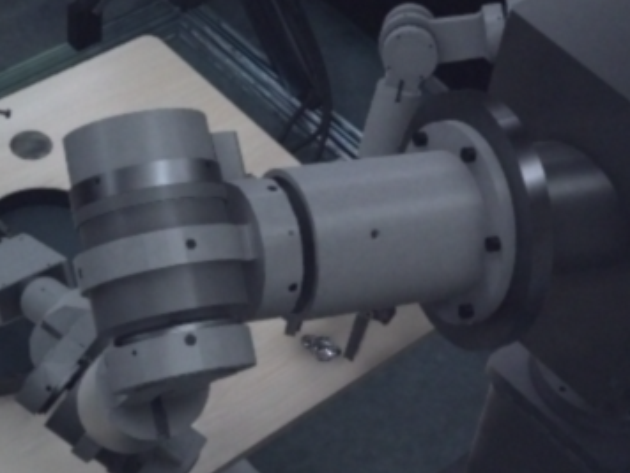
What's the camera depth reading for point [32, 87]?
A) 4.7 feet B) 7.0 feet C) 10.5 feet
B) 7.0 feet
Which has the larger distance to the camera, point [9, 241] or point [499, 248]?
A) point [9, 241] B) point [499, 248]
A) point [9, 241]
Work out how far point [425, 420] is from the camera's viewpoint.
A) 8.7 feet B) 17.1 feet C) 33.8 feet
A) 8.7 feet
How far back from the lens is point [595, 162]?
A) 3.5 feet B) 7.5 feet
A) 3.5 feet
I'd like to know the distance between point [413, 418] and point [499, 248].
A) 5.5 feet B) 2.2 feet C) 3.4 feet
A) 5.5 feet
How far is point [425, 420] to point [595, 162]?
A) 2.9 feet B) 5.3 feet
B) 5.3 feet
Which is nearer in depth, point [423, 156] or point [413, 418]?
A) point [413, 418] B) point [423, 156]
B) point [423, 156]
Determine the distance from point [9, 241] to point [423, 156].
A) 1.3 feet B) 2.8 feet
B) 2.8 feet
